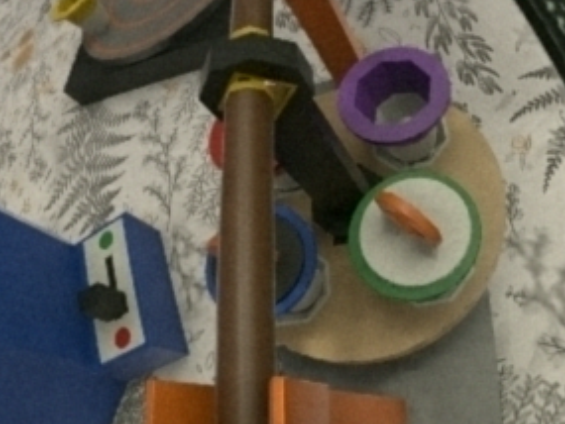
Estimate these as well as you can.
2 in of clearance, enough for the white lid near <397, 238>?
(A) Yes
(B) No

A

